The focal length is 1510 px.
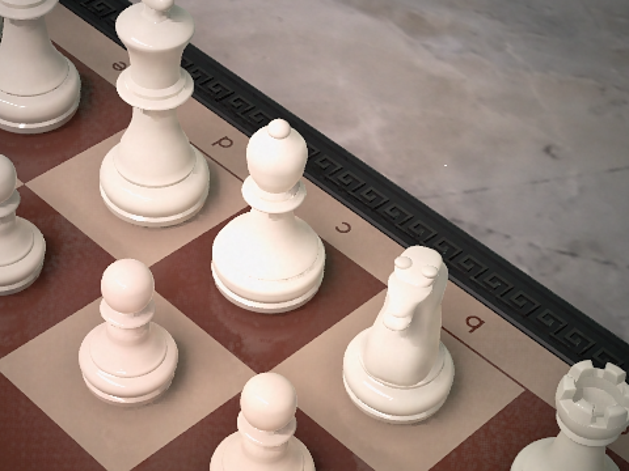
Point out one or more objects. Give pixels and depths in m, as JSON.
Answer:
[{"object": "white chess bishop", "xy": [257, 247], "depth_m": 0.253}, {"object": "white chess knight", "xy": [395, 351], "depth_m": 0.233}, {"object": "white chess rook", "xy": [599, 397], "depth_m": 0.219}]

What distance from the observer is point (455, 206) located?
306mm

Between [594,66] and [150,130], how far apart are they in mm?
124

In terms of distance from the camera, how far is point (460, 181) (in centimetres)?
31.2

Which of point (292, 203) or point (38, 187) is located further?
point (38, 187)

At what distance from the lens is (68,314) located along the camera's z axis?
25.4 centimetres

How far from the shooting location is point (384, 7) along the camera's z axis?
35.3cm

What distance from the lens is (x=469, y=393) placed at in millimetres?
249

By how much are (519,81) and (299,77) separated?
49 millimetres

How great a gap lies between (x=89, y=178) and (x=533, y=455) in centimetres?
10.0

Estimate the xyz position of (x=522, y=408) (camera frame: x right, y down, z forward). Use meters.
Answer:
(0.034, 0.028, 0.248)

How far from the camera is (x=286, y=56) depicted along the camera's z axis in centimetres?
33.7

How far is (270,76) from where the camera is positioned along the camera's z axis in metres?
0.33

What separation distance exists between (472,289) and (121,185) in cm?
6.5

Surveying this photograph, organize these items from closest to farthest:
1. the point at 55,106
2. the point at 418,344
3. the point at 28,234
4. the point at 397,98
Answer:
the point at 418,344, the point at 28,234, the point at 55,106, the point at 397,98

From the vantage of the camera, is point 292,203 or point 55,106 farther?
point 55,106

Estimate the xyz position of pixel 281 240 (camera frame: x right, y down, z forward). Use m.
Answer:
(-0.006, 0.001, 0.253)

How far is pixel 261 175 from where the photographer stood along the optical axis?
24.2 cm
